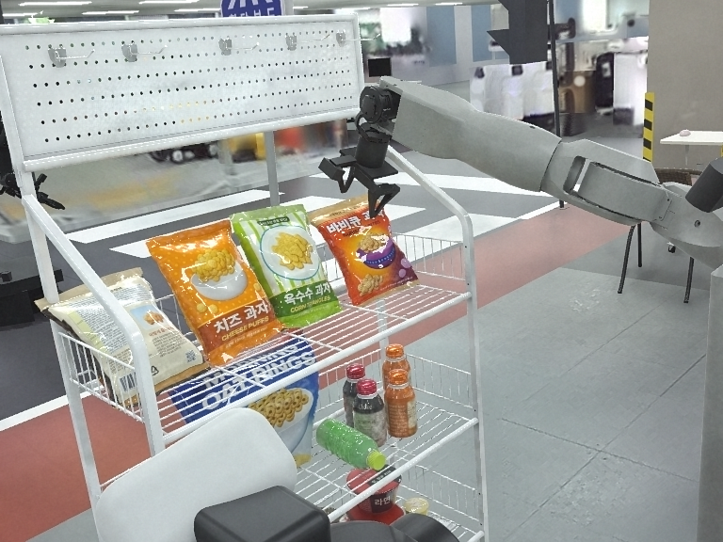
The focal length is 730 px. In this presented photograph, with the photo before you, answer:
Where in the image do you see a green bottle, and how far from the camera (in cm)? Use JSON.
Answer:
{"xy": [358, 452], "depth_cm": 130.0}

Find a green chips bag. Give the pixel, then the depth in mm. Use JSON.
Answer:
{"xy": [283, 233], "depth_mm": 1334}

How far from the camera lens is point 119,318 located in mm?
906

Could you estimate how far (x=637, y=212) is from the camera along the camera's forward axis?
3.727ft

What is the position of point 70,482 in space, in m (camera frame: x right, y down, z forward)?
(-1.031, 0.748, 2.571)

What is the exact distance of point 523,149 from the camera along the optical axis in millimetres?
1176

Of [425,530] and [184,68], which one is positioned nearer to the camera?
[425,530]

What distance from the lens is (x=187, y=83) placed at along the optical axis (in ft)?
3.880

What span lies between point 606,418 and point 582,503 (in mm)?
556

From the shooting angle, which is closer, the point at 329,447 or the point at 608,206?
the point at 608,206

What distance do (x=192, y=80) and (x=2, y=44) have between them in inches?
11.64

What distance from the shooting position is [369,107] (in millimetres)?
1277

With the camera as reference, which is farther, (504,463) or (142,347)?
(504,463)

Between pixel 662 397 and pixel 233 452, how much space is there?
8.481 feet

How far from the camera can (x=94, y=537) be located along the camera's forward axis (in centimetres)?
225.3

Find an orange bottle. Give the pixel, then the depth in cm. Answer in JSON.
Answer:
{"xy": [399, 406], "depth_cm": 139.6}

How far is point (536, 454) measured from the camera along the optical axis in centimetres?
250.0

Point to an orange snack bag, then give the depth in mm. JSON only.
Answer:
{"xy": [233, 295], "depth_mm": 1210}

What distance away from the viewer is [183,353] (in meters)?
1.104

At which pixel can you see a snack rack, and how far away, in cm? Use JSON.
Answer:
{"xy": [24, 149], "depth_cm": 101.5}

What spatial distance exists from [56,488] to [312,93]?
73.73 inches

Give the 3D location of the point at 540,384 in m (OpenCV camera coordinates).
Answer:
(0.740, 0.468, 2.996)
